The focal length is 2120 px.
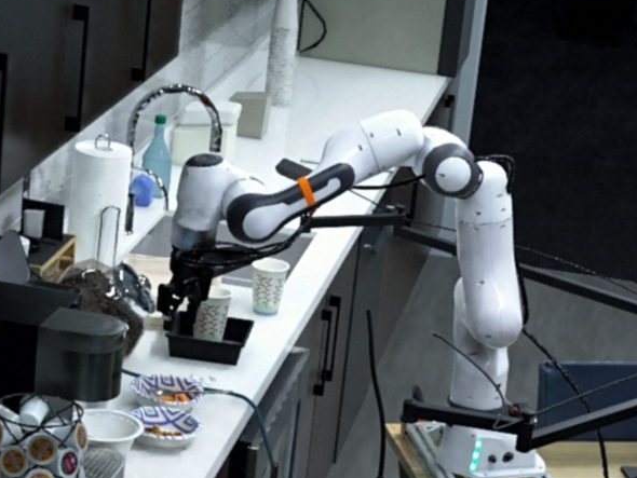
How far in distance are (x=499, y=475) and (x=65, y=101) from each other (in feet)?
3.980

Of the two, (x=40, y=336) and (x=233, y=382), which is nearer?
(x=40, y=336)

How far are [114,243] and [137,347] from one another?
0.403m

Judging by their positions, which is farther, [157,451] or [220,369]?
[220,369]

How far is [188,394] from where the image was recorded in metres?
4.296

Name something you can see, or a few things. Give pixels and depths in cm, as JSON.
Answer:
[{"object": "paper cup", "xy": [272, 282], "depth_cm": 481.6}]

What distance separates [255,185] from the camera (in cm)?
403.0

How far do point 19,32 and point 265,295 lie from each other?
1558 mm

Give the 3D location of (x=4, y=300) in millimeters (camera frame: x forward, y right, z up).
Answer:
(3783, -558, -110)

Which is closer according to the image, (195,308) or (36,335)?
(36,335)

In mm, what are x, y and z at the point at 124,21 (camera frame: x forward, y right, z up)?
(4035, -368, 414)

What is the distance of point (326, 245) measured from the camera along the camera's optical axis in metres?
5.432

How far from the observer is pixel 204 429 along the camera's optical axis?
4164mm

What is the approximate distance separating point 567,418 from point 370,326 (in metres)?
0.460

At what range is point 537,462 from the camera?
14.259 feet

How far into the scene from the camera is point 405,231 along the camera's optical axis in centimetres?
500.2

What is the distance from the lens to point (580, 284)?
4729 millimetres

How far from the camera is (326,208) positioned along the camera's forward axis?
575.7cm
